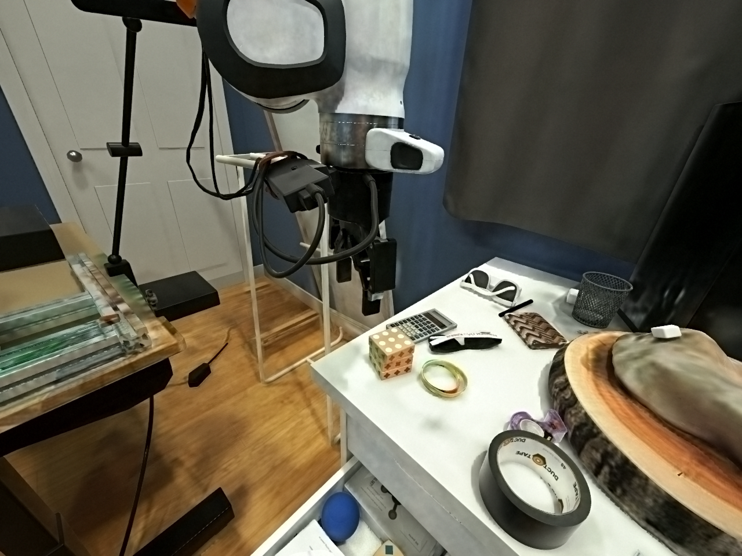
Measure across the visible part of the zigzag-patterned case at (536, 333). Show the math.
True size ≈ 10.9 cm
Edges: (514, 312), (553, 349)
Size in the image = sqrt((553 - 514)^2 + (349 - 312)^2) = 54 px
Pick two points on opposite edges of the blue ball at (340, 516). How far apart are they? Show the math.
True size ≈ 6.4 cm
Edges: (321, 516), (359, 516)
Size in the image = 359 - 321 = 38 px
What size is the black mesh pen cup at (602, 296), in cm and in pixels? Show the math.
True size ≈ 12.5 cm
Edges: (594, 327), (609, 274)
Size in the image = sqrt((609 - 594)^2 + (327 - 274)^2) = 55 px
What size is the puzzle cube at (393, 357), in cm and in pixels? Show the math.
True size ≈ 7.8 cm
Edges: (384, 330), (399, 375)
Size in the image = sqrt((399 - 384)^2 + (375 - 330)^2) = 47 px
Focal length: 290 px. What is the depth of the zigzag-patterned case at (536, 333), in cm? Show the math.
Depth = focal length * true size / size in the image = 290 * 10.9 / 54 = 58.5 cm
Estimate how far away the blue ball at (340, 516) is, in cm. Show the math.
Depth = focal length * true size / size in the image = 290 * 6.4 / 38 = 48.8 cm
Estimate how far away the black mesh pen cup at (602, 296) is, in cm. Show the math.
Depth = focal length * true size / size in the image = 290 * 12.5 / 55 = 65.9 cm
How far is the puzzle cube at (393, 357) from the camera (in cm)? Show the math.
Depth = focal length * true size / size in the image = 290 * 7.8 / 47 = 48.1 cm
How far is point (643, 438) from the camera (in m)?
0.33
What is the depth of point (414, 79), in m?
1.01
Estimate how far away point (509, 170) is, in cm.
76.5
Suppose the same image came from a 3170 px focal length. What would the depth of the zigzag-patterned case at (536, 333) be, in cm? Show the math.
Depth = focal length * true size / size in the image = 3170 * 10.9 / 54 = 639.9 cm
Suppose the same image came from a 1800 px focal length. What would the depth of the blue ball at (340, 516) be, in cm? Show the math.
Depth = focal length * true size / size in the image = 1800 * 6.4 / 38 = 303.2 cm
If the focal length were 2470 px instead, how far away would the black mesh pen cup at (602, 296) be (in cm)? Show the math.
Depth = focal length * true size / size in the image = 2470 * 12.5 / 55 = 561.4 cm
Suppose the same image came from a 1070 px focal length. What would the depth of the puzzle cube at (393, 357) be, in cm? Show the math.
Depth = focal length * true size / size in the image = 1070 * 7.8 / 47 = 177.6 cm
